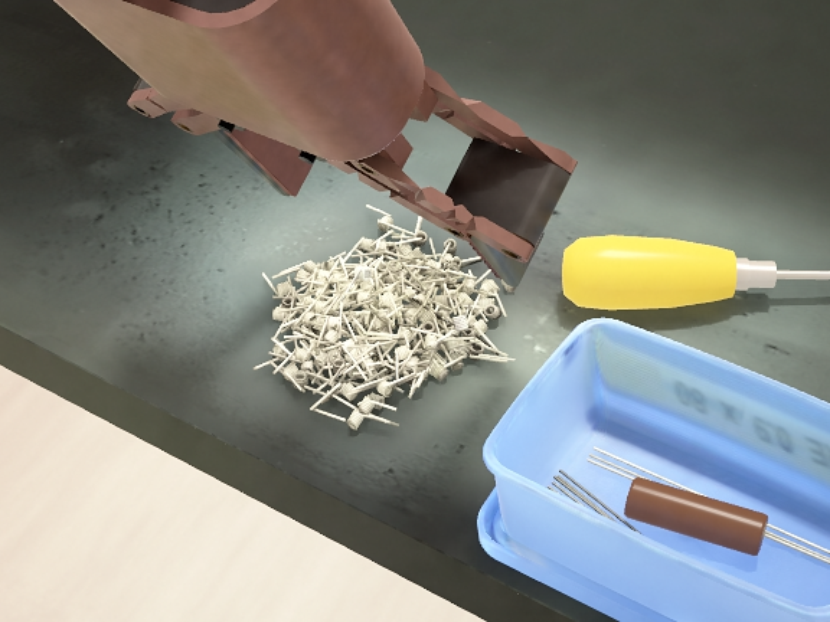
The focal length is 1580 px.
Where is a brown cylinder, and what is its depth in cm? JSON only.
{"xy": [690, 517], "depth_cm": 46.7}
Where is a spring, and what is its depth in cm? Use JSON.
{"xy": [477, 347], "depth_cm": 54.2}
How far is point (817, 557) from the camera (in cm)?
46.3
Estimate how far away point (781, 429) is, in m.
0.472
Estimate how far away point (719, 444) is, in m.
0.490
